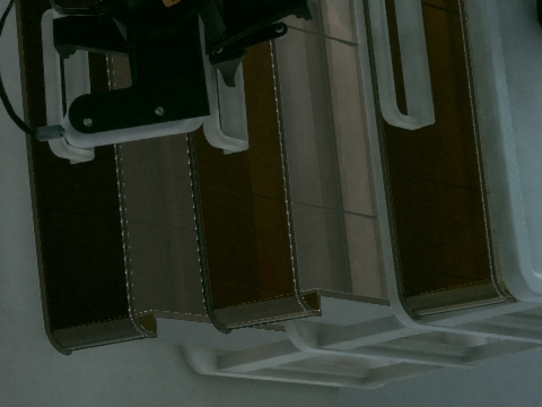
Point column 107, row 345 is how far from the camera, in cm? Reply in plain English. 183 centimeters or so.
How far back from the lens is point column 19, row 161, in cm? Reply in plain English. Roughly 180 centimeters from the viewpoint.
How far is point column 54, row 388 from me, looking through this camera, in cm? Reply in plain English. 178 centimeters, roughly.
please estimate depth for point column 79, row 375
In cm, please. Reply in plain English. Somewhere near 180 centimeters.
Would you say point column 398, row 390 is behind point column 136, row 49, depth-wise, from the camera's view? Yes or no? yes
